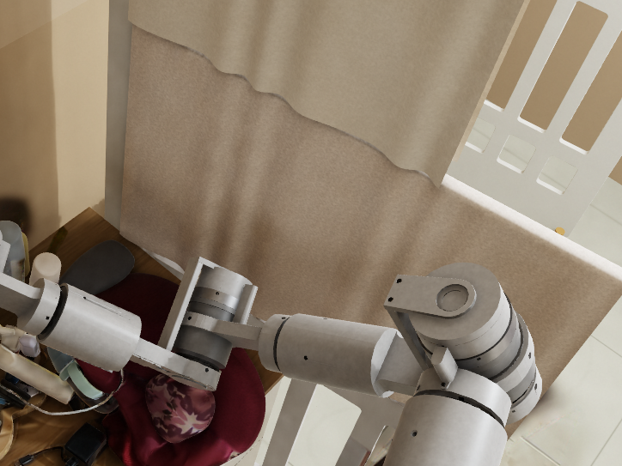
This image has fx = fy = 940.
Could you estimate how far the dark grey pouch at (103, 265) is from the camera? In cm, please. Round it. Say it as you would aloud. -> One hundred forty centimetres.
Estimate the real-world distance between the spot at pixel (202, 465) and the dark grey pouch at (103, 265). In cm, please. Round it. Say it as you would aloud. -> Thirty-four centimetres.
Measure the straight-line distance from the spot at pixel (569, 242) to the spot at pixel (514, 214). In cm, please. Round it. Say it as you would aloud. -> Seven centimetres.
The spot at pixel (569, 242) is how far from the camera? In cm, please. Round it. Say it as you would aloud. -> One hundred eight centimetres.
